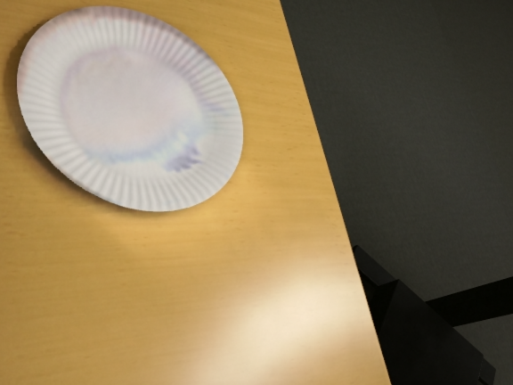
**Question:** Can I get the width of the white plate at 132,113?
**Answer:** 22.7 cm

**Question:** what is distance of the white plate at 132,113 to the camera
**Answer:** 52.2 cm

